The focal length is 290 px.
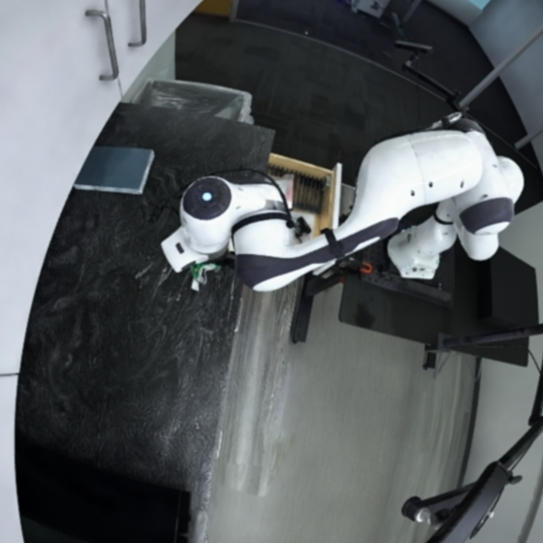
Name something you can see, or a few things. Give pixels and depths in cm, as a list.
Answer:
- open drawer (330, 221): 99.6 cm
- trash bin (135, 97): 98.4 cm
- black slotted organizer (315, 209): 107.5 cm

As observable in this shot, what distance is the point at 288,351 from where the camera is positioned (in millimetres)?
1640

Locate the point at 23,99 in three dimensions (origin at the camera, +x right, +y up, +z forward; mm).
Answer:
(-224, 156, 166)

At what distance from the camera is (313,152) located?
205.2 cm

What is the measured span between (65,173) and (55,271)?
0.550m

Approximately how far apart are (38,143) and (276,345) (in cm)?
154.8

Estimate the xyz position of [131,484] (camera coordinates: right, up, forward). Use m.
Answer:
(-0.351, -0.521, 0.535)

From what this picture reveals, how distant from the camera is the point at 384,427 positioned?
1.638 meters

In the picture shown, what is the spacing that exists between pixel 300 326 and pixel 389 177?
1321mm

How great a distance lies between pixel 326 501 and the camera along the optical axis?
1.429 m

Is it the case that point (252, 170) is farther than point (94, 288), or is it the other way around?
point (94, 288)

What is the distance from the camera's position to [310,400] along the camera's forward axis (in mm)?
1591

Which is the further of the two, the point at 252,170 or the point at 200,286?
the point at 200,286

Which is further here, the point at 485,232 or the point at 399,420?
the point at 399,420

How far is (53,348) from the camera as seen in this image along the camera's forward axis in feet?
2.069

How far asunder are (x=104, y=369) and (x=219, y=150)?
0.738m

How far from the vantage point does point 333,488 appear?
146.3cm

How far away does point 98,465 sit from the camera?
575mm
